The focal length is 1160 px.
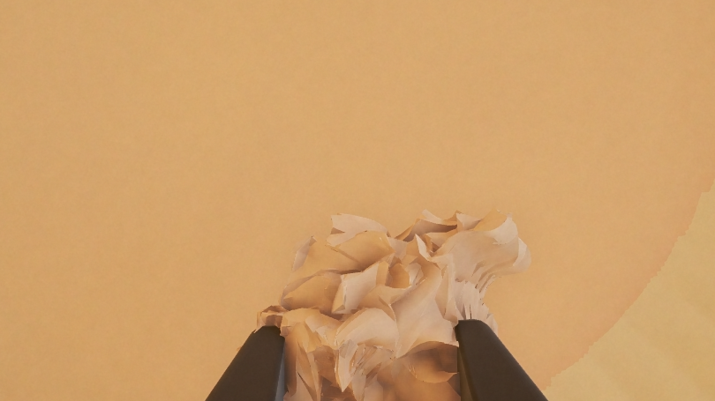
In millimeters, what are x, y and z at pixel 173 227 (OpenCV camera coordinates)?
(-28, 4, 174)

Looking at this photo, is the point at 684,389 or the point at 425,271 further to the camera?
the point at 684,389

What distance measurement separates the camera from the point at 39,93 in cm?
17.4

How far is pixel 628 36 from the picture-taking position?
0.17 m

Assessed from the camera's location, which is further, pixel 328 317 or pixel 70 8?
pixel 70 8

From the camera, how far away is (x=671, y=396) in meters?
0.17

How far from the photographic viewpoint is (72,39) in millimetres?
173

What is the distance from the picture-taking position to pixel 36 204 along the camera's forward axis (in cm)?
17.5

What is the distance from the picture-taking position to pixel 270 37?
6.72 inches

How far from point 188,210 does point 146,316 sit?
1.7 centimetres

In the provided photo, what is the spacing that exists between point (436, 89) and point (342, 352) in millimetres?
74

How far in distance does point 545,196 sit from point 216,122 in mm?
50

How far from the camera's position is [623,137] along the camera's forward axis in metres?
0.17

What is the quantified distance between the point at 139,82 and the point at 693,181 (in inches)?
3.27

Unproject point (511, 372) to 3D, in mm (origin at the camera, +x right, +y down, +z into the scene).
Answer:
(13, 15, 99)

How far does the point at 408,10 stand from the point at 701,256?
0.182ft

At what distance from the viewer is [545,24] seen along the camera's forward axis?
16.8 centimetres

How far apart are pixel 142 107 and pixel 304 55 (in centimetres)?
2.6

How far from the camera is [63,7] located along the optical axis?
173 mm

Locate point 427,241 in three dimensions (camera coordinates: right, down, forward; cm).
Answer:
(0.7, 0.4, 11.4)

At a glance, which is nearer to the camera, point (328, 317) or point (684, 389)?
point (328, 317)
